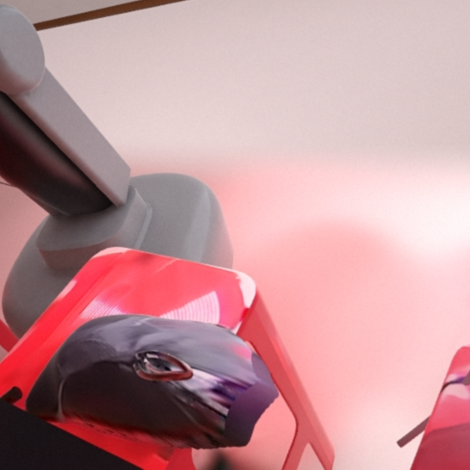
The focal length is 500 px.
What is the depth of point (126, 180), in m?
1.169
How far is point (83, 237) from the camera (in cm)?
110.8
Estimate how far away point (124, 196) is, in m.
1.151
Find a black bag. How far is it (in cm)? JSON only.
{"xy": [185, 393], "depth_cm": 49.2}
